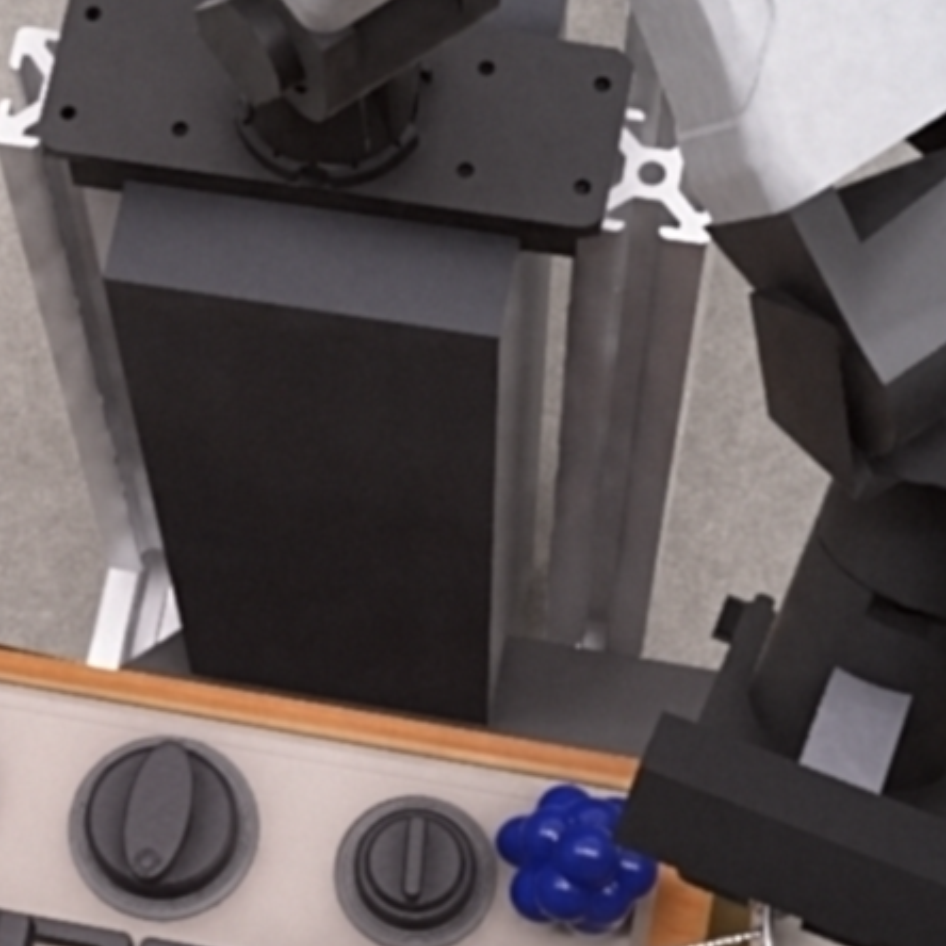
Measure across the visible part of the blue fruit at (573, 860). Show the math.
Actual size ~ 4.9 cm
Edge pixels: (541, 796), (609, 932)
Apparent size = sqrt((609 - 541)**2 + (932 - 796)**2) = 152 px
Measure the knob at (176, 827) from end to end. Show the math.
Actual size ~ 6.2 cm
Edge pixels: (68, 827), (259, 827)
Apparent size = 259 - 68 = 191 px
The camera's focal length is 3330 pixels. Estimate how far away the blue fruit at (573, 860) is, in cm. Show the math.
Distance from the camera = focal length * actual size / apparent size = 3330 * 4.9 / 152 = 107.3 cm
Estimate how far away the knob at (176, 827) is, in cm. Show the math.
Distance from the camera = focal length * actual size / apparent size = 3330 * 6.2 / 191 = 108.1 cm
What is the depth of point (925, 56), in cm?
74.2
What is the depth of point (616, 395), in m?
1.311
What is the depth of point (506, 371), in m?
1.209
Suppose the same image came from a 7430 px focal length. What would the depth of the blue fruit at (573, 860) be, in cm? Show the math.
Distance from the camera = focal length * actual size / apparent size = 7430 * 4.9 / 152 = 239.5 cm
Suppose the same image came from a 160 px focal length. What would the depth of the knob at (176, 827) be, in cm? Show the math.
Distance from the camera = focal length * actual size / apparent size = 160 * 6.2 / 191 = 5.2 cm
